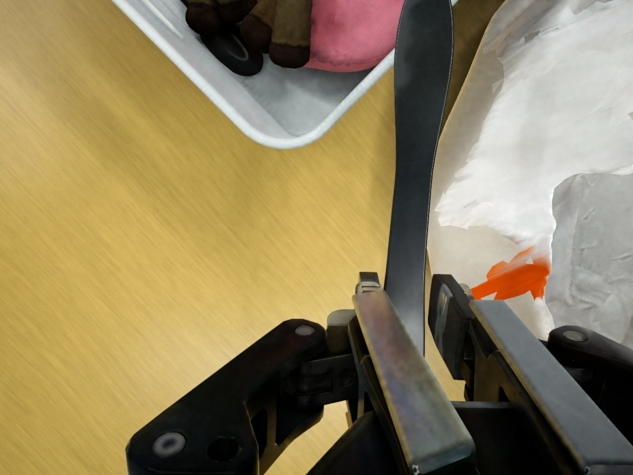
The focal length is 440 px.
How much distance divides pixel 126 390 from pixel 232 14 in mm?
323

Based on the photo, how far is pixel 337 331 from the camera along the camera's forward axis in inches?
5.06

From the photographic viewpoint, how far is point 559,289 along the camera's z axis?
0.368 meters

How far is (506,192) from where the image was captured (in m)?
0.254

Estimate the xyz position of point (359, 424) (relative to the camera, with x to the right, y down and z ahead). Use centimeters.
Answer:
(0.9, 3.8, 8.9)

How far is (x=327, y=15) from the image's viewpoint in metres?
0.308

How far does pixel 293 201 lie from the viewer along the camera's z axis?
14.36 inches

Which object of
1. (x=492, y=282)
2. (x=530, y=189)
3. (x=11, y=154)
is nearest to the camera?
(x=530, y=189)

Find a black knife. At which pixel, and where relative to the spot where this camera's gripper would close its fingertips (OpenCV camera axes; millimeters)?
(415,33), offset (-1, -91, -22)

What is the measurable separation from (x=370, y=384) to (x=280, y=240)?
0.282 metres

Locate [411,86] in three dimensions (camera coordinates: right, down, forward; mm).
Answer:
(32, -52, 152)

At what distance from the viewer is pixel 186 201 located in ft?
1.199

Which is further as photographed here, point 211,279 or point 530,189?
point 211,279

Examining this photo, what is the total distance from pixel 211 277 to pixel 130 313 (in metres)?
0.078

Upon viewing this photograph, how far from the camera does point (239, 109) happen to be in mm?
215

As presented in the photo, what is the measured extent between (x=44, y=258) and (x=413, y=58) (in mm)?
355

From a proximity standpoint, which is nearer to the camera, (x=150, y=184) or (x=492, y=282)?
(x=492, y=282)

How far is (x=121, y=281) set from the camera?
1.237ft
